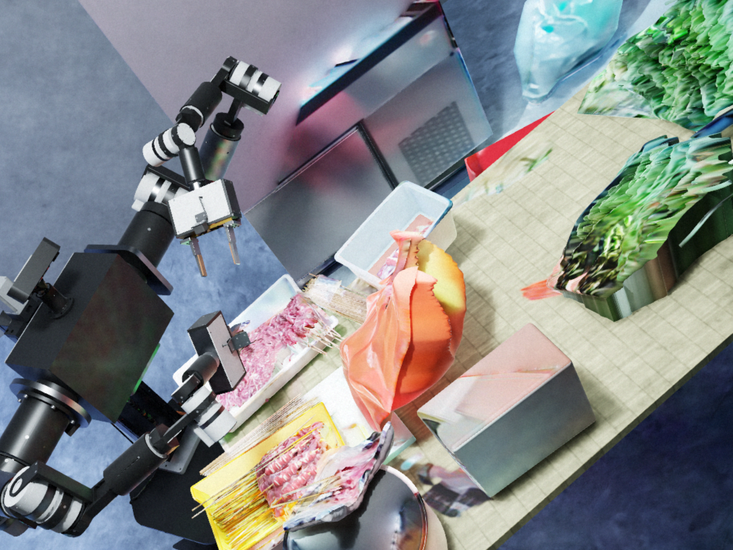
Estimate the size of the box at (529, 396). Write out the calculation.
Physical span ≈ 26.5 cm
Opposite edges: (452, 458), (572, 363)
Span in the image = sqrt((572 - 452)^2 + (458 - 363)^2) = 153 px
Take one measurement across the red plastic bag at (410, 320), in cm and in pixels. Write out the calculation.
Physical span ≈ 39.7 cm
Opposite edges: (366, 421), (442, 250)
Span in the image = sqrt((442 - 366)^2 + (421 - 250)^2) = 187 px
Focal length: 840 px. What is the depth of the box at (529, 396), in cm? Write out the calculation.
Distance from the camera = focal length * physical span / span in the image = 840 * 26.5 / 153 = 145.5 cm
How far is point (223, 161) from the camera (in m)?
2.142
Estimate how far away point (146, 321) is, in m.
2.104
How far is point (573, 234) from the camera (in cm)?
180.2
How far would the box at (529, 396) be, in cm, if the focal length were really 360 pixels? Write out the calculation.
Distance from the camera = focal length * physical span / span in the image = 360 * 26.5 / 153 = 62.4 cm
